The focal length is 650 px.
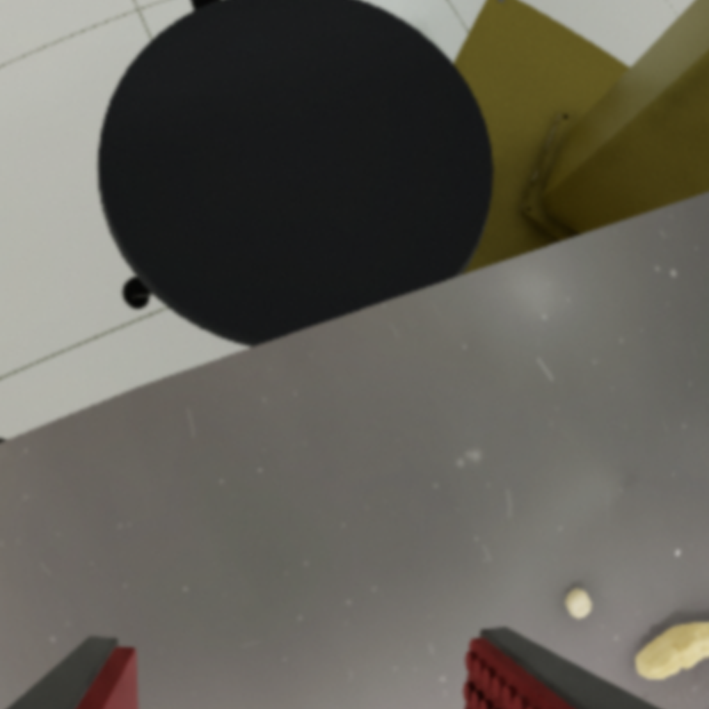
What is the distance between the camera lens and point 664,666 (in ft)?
0.599

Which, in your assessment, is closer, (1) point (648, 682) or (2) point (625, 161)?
(1) point (648, 682)

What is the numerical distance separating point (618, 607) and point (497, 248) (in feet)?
2.102

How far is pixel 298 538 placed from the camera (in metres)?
0.184

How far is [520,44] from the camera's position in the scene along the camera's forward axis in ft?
2.777

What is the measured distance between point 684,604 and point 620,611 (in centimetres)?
2.9

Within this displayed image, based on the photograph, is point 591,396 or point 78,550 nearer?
point 78,550

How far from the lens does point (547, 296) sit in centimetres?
20.6

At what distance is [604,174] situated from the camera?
2.172 ft

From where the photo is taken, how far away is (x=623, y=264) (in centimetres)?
21.3

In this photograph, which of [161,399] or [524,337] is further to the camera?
[524,337]

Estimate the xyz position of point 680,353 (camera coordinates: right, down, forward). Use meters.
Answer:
(0.117, -0.001, 0.212)

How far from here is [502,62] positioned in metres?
0.836

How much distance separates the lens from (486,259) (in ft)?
2.589

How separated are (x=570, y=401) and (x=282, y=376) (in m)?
0.093

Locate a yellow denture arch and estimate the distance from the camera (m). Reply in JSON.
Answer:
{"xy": [675, 655], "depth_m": 0.185}

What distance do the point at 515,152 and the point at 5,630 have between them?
0.809m

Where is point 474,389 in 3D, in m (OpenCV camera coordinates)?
(0.037, 0.011, 0.198)
